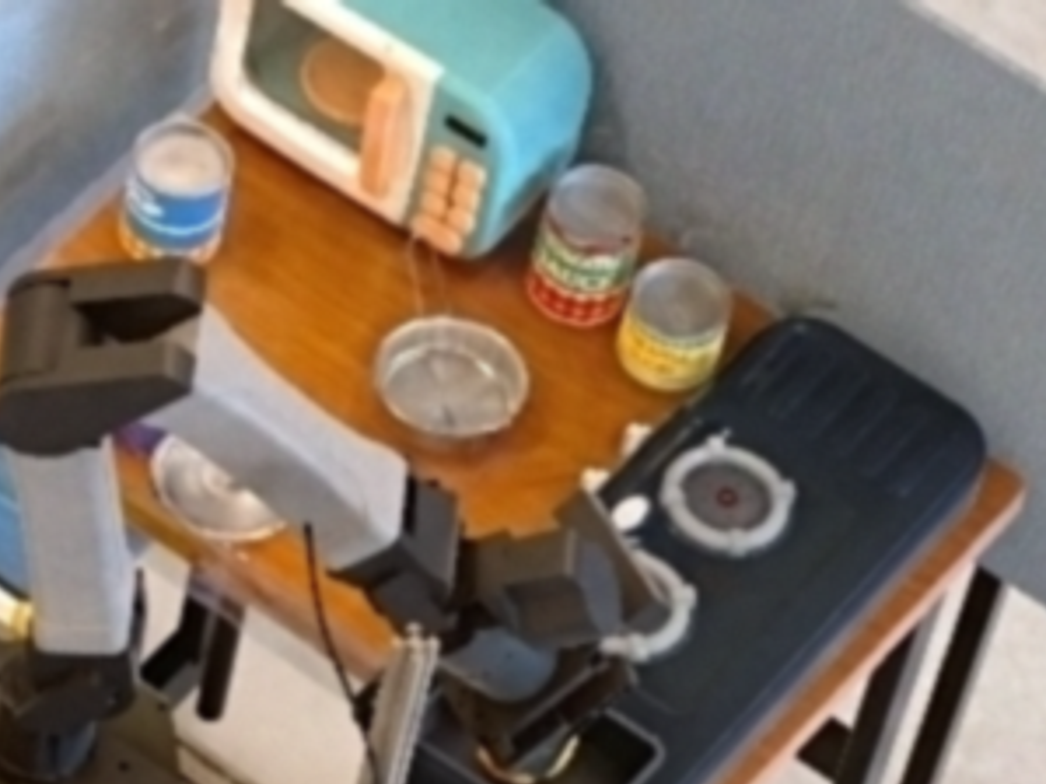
[request] Range to the yellow pineapple can located at (655, 316)?
[reply] 4.69 metres
[request] Report the point-to-point distance between the yellow pineapple can located at (655, 316) and the silver metal pan located at (460, 376).
[reply] 0.13 metres
[request] How wide is the yellow pineapple can located at (655, 316), for grasping purposes?
[reply] 0.06 metres
